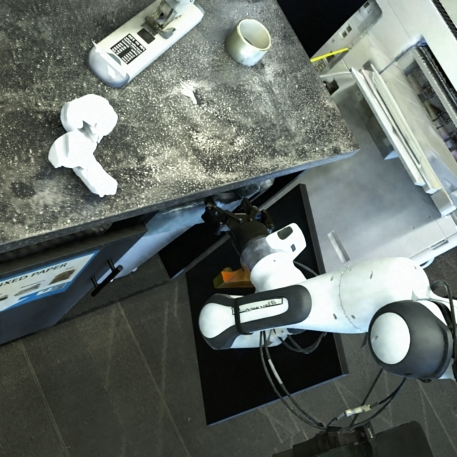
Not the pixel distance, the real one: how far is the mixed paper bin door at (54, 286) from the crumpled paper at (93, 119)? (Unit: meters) 0.46
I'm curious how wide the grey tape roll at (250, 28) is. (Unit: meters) 0.08
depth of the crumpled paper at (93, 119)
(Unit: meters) 0.95
